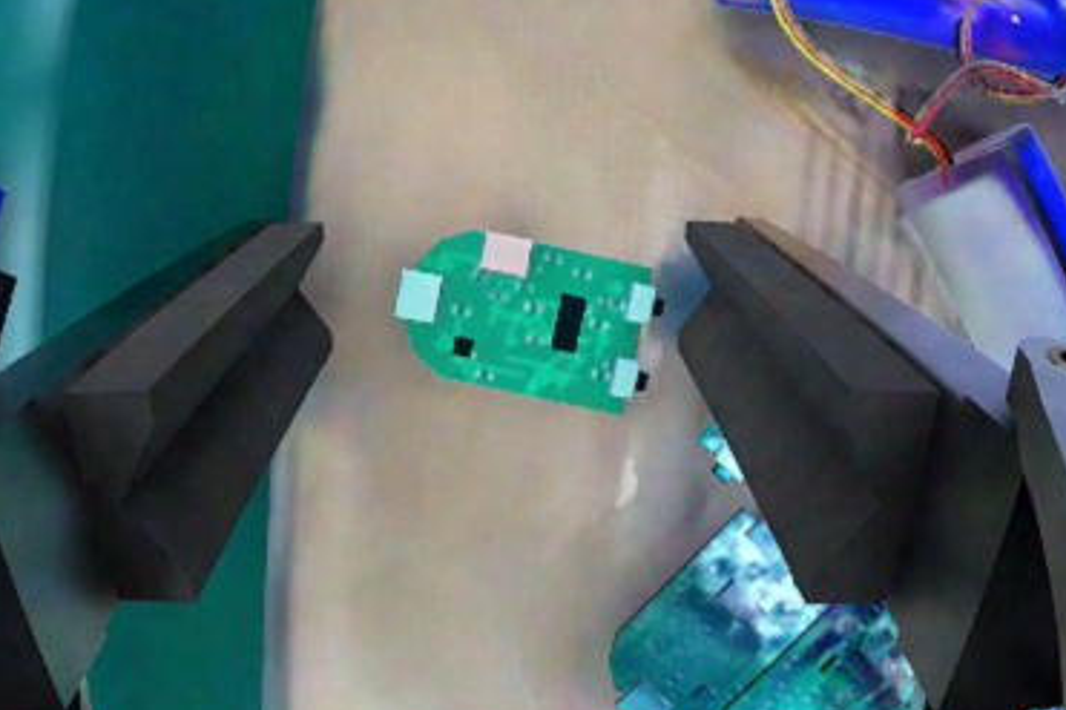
The green circuit board near 464,309 length?
[A] 6.8 centimeters [B] 3.8 centimeters
B
Tell me the distance between the camera and the green circuit board near 464,309.
[A] 20.4 centimeters [B] 7.9 centimeters [C] 4.9 centimeters [D] 12.7 centimeters
D
Wider than 4 centimeters? I mean the green circuit board near 464,309.
[A] Yes [B] No
B
Please determine how far apart the green circuit board near 464,309 and the circuit board near 731,622 are.
[A] 6.8 centimeters [B] 10.9 centimeters
A
